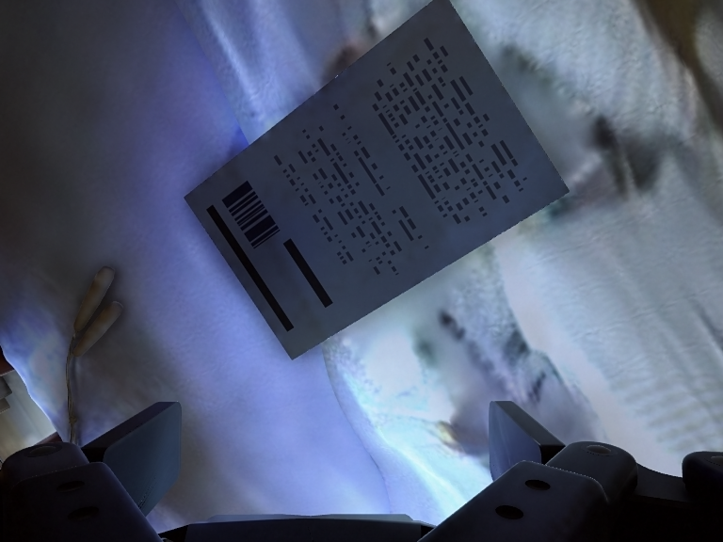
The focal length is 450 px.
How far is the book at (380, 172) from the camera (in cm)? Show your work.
Real size ≈ 19.5 cm
Edges: (230, 267), (507, 92)
Size in the image = √((507 - 230)² + (267 - 92)²) = 328 px
Distance = focal length × real size / size in the image = 450 × 19.5 / 328 = 26.8 cm
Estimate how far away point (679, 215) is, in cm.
24.0
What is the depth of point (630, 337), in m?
0.256
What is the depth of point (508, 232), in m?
0.272
